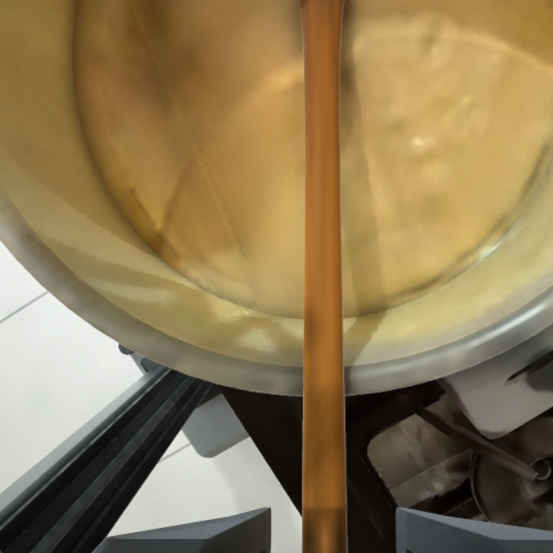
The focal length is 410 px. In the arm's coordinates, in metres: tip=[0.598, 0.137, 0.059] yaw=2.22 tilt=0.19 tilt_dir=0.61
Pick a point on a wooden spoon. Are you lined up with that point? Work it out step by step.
Wooden spoon: pixel (317, 31)
Spot straight below the gripper: (332, 506)
Error right in the picture ~ -0.005 m
Error up in the picture ~ 0.197 m
Picture right, in the arm's axes = (cos(yaw), sin(yaw)) = (cos(2.22), sin(2.22)) = (-0.605, 0.797)
Picture up, in the arm's axes = (-sin(yaw), cos(yaw)) = (-0.797, -0.605)
Move = error right * picture right + error up * picture up = -0.005 * (-0.605, 0.797) + 0.197 * (-0.797, -0.605) = (-0.154, -0.123) m
New position = tip + move = (0.598, 0.137) + (-0.154, -0.123) = (0.444, 0.014) m
Distance to move = sqrt((-0.154)**2 + (-0.123)**2) = 0.197 m
Lined up (within 0.02 m)? 0.197 >= 0.02, so no
